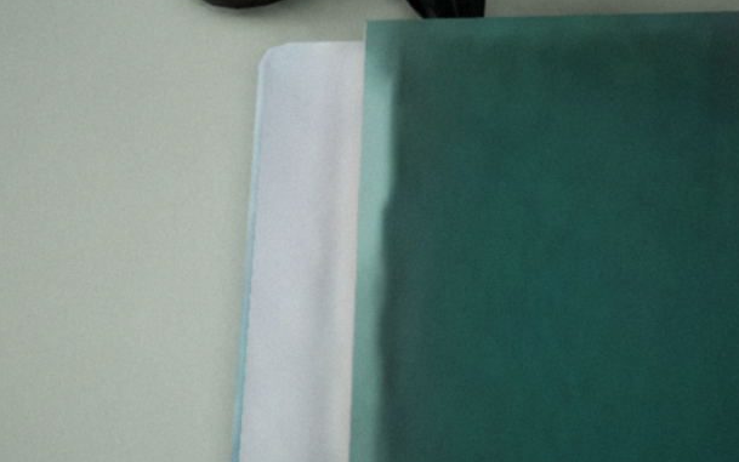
The spot at pixel column 181, row 353 is at a depth of 984 millimeters.
The spot at pixel column 225, row 53 is at a depth of 1079 millimeters.
The spot at pixel column 261, row 119 is at a depth of 1035 millimeters.
The spot at pixel column 517, row 109 is at a depth of 1020 millimeters.
The spot at pixel column 302, row 117 is at a depth of 1034 millimeters.
The spot at pixel column 239, row 283 is at a depth of 1004 millimeters.
From the spot at pixel column 225, row 53 to the spot at pixel column 517, row 109 it is 119 millimeters.
